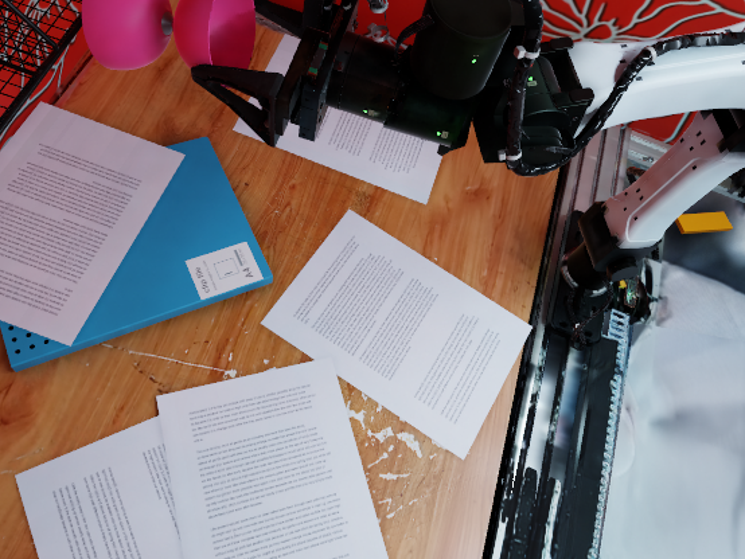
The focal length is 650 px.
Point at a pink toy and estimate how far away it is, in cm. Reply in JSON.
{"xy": [218, 31], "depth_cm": 53.8}
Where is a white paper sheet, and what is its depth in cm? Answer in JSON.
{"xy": [332, 312], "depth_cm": 83.1}
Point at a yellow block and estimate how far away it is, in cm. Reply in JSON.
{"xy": [691, 225], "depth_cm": 100.5}
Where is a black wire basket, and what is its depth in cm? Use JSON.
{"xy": [54, 54], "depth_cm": 54.2}
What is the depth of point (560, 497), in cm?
78.5
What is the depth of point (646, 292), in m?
0.970
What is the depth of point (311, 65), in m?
0.466
